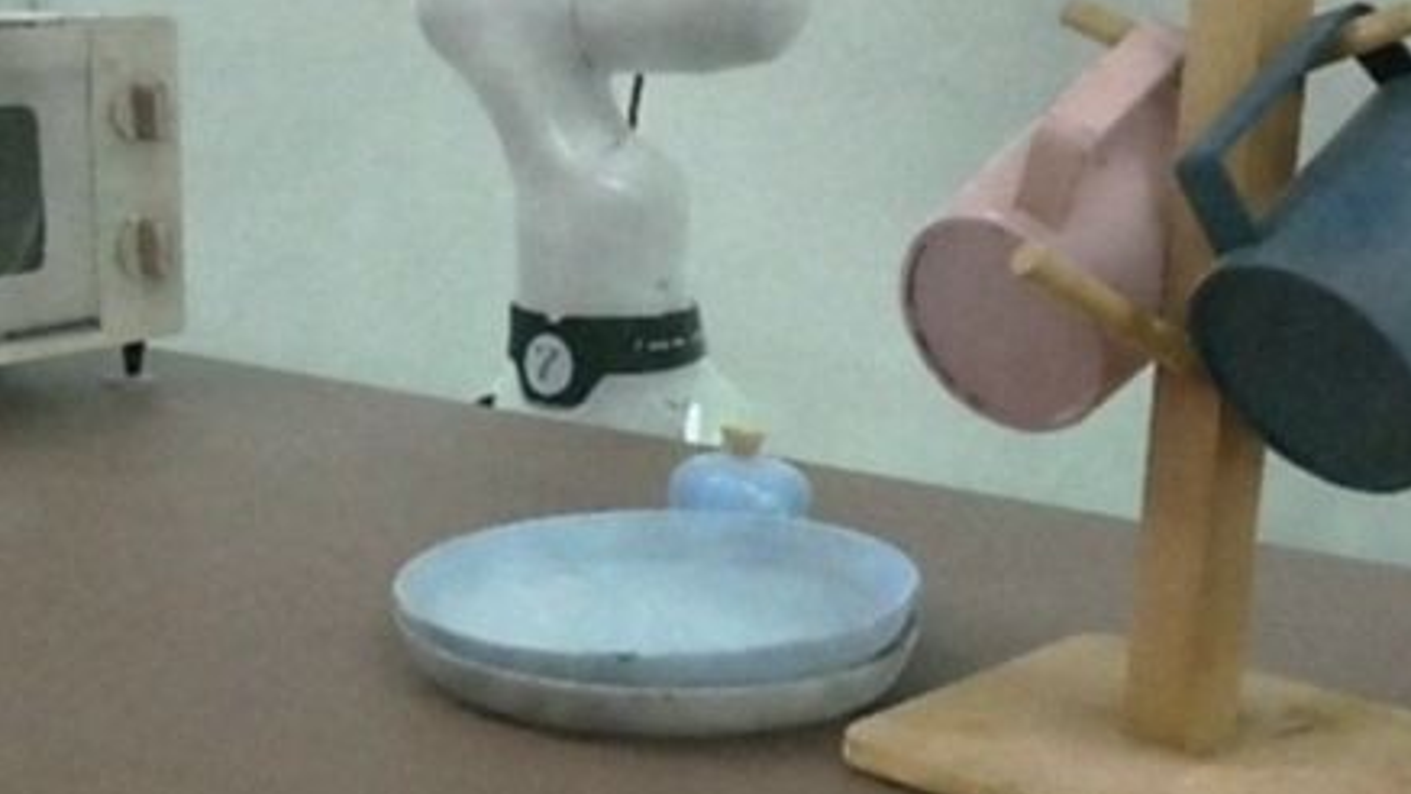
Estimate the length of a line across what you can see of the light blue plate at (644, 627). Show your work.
True span ≈ 18.3 cm
Edge pixels: (397, 598), (916, 598)
Span in pixels = 916 - 397 = 519 px
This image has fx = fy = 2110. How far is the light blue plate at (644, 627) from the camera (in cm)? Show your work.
Depth = focal length × true span / span in pixels = 2110 × 18.3 / 519 = 74.4 cm
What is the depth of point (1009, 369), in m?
0.648
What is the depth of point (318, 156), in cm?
193.3
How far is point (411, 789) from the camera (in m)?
0.631
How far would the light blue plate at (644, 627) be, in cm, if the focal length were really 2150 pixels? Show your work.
Depth = focal length × true span / span in pixels = 2150 × 18.3 / 519 = 75.8 cm
